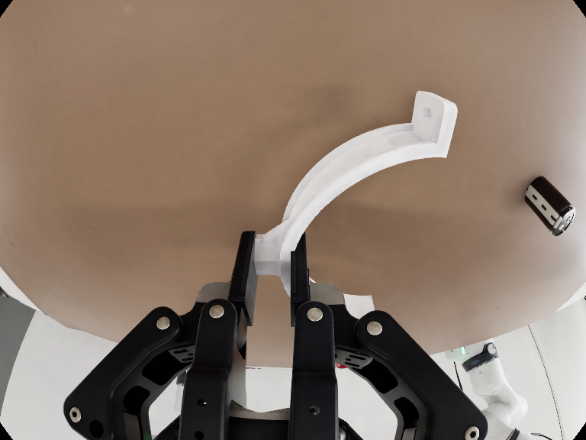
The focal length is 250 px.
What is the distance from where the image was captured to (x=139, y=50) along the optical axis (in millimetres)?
83

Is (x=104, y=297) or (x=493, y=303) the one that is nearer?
(x=104, y=297)

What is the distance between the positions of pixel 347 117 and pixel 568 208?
18.3 centimetres

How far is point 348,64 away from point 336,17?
0.024 metres

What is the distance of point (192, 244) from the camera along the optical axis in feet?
0.557

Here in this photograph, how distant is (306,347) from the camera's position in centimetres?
6.3

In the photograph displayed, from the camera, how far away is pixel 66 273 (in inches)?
8.29

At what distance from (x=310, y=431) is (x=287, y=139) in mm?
120

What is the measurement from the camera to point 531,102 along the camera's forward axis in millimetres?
94

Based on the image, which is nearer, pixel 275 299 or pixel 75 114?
pixel 75 114

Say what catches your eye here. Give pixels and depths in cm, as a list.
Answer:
- black cylindrical capacitor (553, 209): 11.0 cm
- white curved bracket (422, 137): 7.5 cm

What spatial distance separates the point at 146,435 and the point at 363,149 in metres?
0.130

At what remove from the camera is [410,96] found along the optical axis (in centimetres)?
10.4

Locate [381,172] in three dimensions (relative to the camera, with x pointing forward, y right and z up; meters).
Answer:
(0.134, 0.052, 0.028)

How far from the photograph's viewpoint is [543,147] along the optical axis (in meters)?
0.113

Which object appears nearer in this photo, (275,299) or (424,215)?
(424,215)

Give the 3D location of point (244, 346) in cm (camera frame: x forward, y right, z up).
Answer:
(8.4, -1.8, -4.8)

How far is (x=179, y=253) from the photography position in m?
0.177
